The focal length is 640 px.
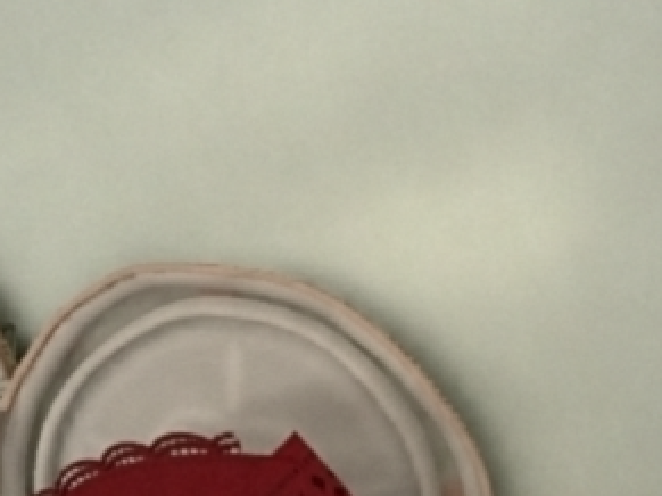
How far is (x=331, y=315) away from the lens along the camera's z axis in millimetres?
196

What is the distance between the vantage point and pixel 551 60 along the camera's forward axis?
203mm

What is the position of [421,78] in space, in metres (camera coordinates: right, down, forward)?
(0.031, -0.052, 0.213)

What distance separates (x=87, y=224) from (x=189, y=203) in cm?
4.0

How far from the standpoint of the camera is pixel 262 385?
0.210 m

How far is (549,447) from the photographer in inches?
7.88

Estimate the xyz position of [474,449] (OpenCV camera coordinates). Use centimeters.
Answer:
(4.3, 6.0, 17.9)

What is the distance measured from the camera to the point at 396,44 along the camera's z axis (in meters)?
0.215

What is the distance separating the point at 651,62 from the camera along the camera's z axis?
0.195 metres

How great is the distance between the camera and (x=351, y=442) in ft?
0.662

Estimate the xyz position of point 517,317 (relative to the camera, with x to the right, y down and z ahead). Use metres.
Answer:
(0.063, 0.024, 0.204)

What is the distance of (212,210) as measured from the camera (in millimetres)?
231

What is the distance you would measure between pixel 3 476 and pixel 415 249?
163 mm

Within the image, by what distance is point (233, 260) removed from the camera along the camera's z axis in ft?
0.750

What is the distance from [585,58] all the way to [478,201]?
0.054 m
